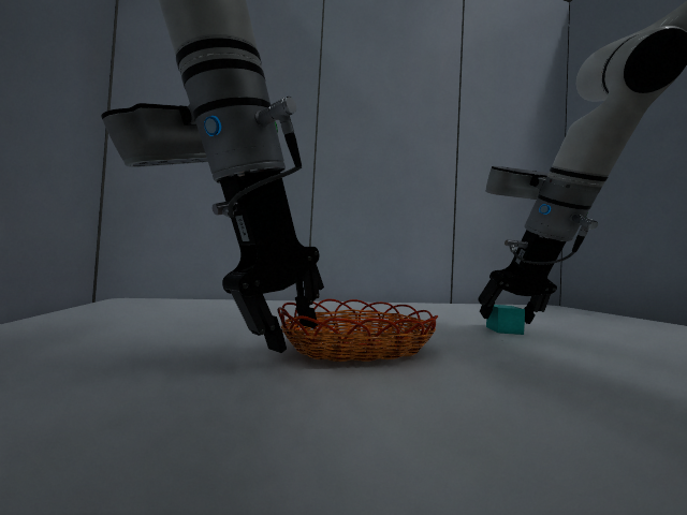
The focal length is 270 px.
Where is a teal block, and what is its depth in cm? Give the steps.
Position in the image: (500, 320)
Edges: (504, 333), (506, 305)
Size in the image = sqrt((506 - 504)^2 + (333 - 305)^2) = 28 px
Physical size: about 4.3 cm
Depth = focal length * physical size / size in the image = 270 * 4.3 / 28 = 41.5 cm
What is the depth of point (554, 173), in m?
0.334
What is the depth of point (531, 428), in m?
0.164
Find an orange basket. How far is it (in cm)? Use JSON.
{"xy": [315, 338], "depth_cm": 24.1}
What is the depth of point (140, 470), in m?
0.117
